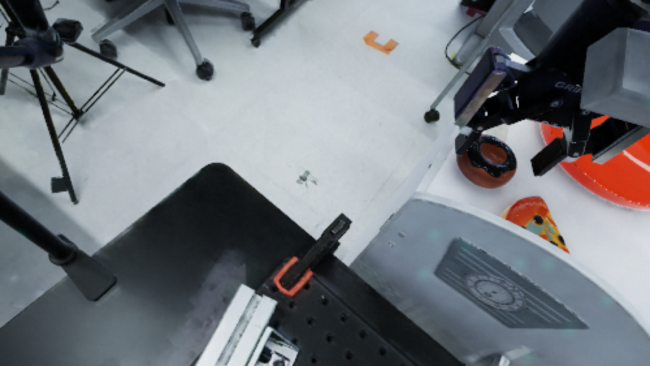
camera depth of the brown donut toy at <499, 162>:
36.5 cm.
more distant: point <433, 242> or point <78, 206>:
Point <78, 206>.
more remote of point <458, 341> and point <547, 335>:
Point <458, 341>.
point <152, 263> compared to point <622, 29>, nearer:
Point <622, 29>.
